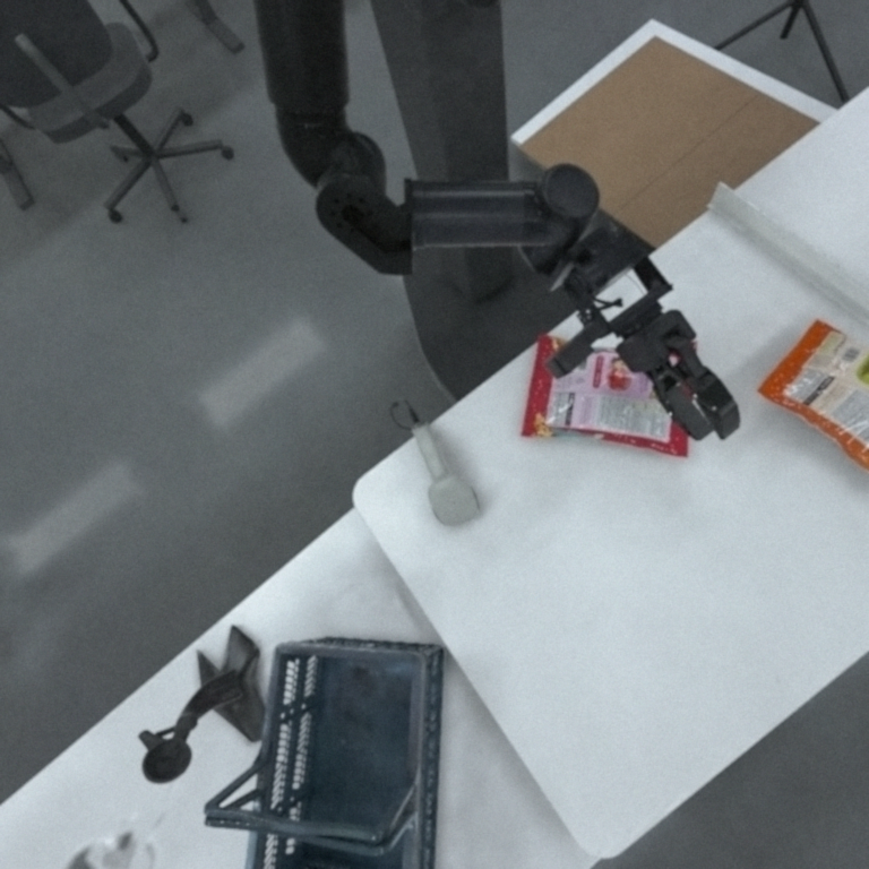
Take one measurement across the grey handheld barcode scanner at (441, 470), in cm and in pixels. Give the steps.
Real size ≈ 17.0 cm
Endpoints: (421, 420), (462, 523)
Size in pixels = √((462 − 421)² + (523 − 420)²) = 111 px
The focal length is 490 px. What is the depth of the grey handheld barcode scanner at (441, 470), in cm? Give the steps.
Distance = focal length × real size / size in pixels = 490 × 17.0 / 111 = 75.0 cm
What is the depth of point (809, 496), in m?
0.677
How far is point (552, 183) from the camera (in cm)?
57.1
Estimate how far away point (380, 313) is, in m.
1.817
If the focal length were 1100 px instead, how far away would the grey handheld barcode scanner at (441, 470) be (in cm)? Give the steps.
Distance = focal length × real size / size in pixels = 1100 × 17.0 / 111 = 168.5 cm
